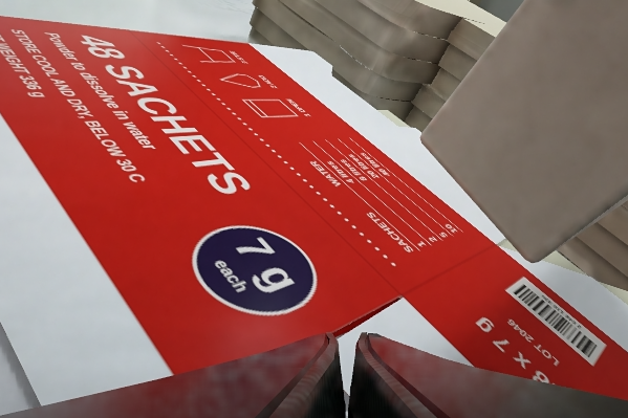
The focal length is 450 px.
**Question:** Sideways and up-down adjustment to point the claw at point (17, 136)? A rough figure will do.
**Answer:** 4 in left, then 1 in up

**Question:** Tell me whether point (254, 179) or point (606, 251) is closer to the end effector's fingertips.
**Answer:** point (254, 179)

**Question:** How far does the arm still need to advance before the fingertips are even with point (17, 136)? A rough figure will do.
**Answer:** approx. 4 in

